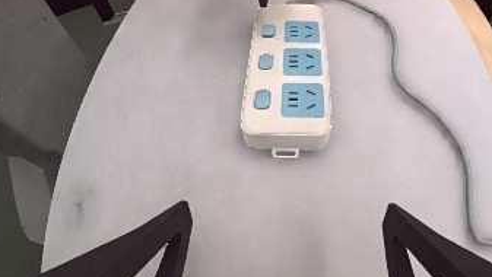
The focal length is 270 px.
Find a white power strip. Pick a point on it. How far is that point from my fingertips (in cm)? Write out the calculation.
Where the fingertips would meet: at (286, 215), depth ~ 11.7 cm
White power strip: at (297, 37), depth ~ 24.4 cm
Forward = object depth - fingertip depth = 24.4 - 11.7 = 12.7 cm
Right of the fingertips ~ 1.2 cm
Down from the fingertips ~ -13.9 cm
Total distance = sqrt(forward**2 + right**2 + down**2) = sqrt(12.7**2 + 1.2**2 + (-13.9)**2) = 18.9 cm
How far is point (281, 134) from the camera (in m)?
0.20
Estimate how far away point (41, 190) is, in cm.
45.8
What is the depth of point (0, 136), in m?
0.24
